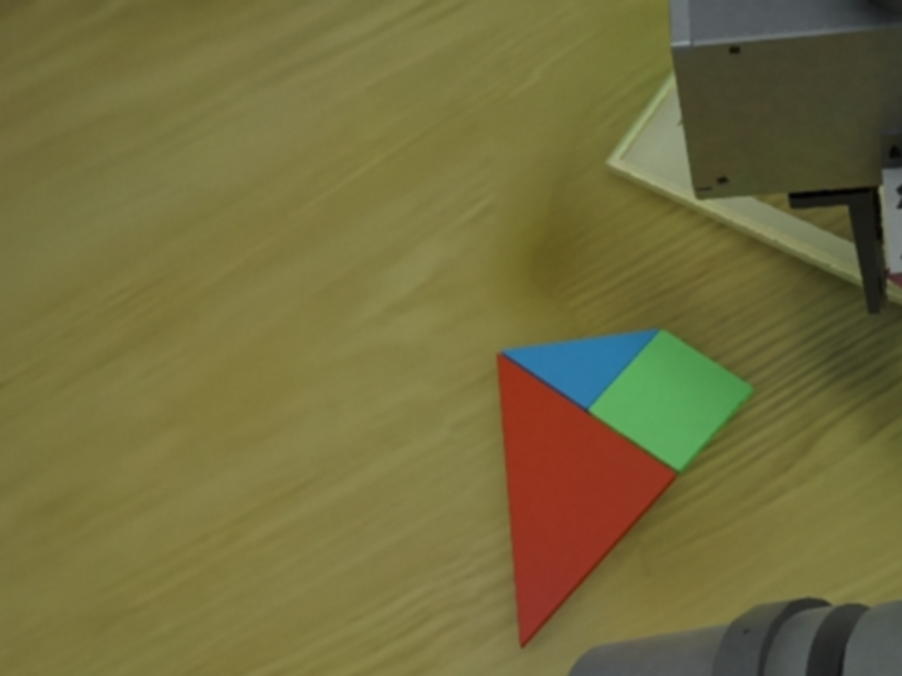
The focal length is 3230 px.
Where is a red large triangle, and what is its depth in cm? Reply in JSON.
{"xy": [559, 454], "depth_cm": 113.8}
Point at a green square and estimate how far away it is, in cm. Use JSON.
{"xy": [673, 375], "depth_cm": 114.9}
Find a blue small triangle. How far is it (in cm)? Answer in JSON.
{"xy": [583, 364], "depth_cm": 115.6}
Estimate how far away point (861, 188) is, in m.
1.046
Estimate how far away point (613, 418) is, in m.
1.143
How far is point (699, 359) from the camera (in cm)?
115.1
